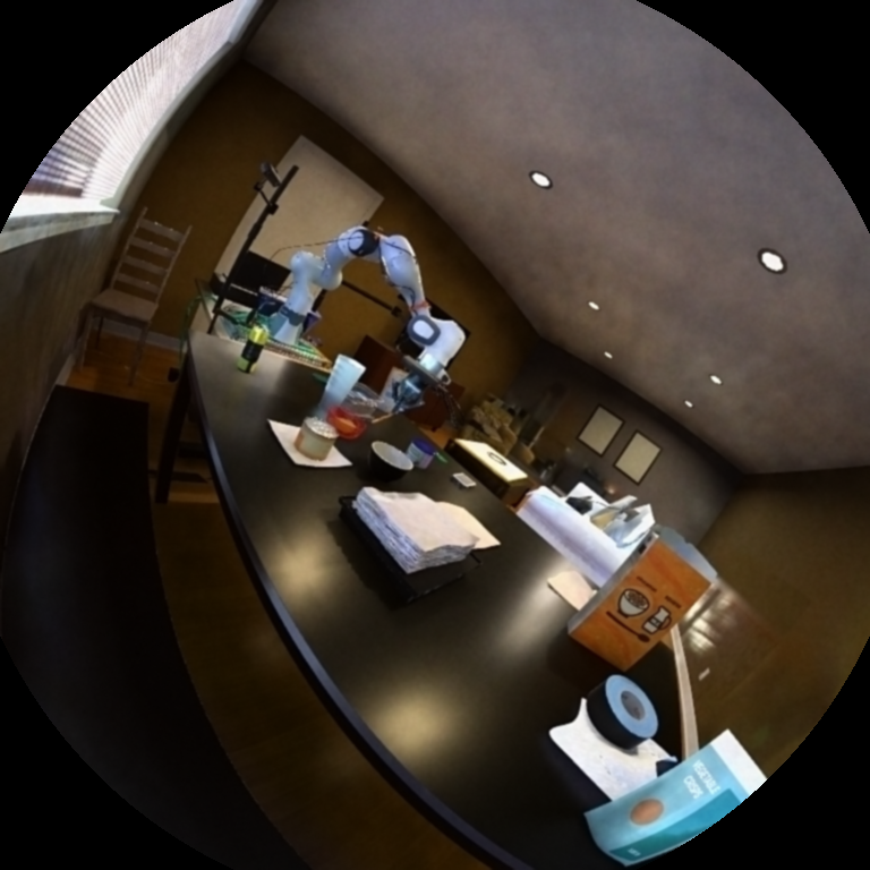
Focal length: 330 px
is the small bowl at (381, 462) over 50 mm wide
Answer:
Yep.
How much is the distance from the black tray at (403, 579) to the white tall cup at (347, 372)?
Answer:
Approximately 654 mm.
